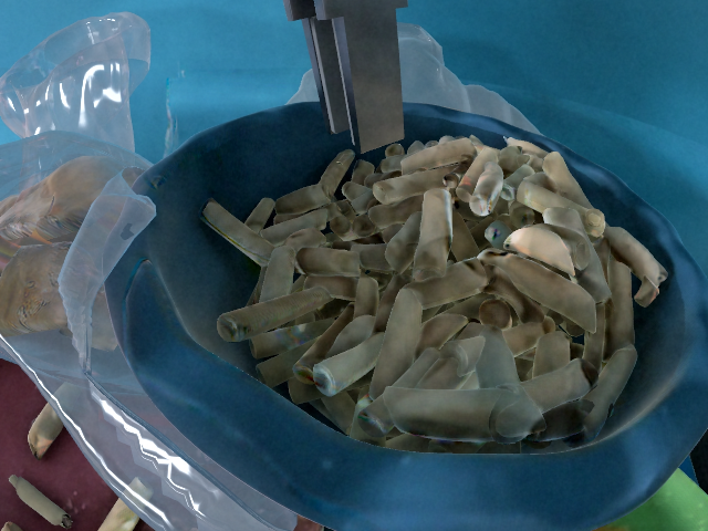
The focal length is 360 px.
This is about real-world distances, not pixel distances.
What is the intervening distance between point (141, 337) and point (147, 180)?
7.8 cm

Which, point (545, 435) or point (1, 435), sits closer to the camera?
point (545, 435)

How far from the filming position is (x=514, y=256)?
117mm

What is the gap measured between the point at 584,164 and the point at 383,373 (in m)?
0.162

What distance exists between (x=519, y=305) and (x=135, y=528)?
0.562ft

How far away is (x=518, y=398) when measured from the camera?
7.2 cm

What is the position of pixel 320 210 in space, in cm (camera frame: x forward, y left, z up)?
(19.0, 1.8, 2.9)

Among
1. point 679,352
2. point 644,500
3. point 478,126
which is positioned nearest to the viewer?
point 644,500

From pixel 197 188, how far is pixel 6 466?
0.571 ft

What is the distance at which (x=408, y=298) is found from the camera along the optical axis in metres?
0.120

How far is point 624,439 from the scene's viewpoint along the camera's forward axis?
0.050 metres

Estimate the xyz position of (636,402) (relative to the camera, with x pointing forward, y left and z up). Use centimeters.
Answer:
(8.3, -8.7, -4.2)

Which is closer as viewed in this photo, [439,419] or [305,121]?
[439,419]

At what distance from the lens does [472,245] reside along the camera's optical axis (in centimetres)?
15.3

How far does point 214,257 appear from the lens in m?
0.164

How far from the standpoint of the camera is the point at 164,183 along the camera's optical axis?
0.124m

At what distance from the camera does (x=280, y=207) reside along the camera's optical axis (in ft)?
0.647

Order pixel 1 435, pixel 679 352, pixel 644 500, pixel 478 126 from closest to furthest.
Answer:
pixel 644 500
pixel 679 352
pixel 1 435
pixel 478 126

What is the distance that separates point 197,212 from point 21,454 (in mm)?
154

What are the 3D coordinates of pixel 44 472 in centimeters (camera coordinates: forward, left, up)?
(10.5, 14.2, -9.5)

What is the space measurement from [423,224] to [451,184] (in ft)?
0.116

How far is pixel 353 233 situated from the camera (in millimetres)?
197

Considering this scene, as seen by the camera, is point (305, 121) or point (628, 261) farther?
point (305, 121)
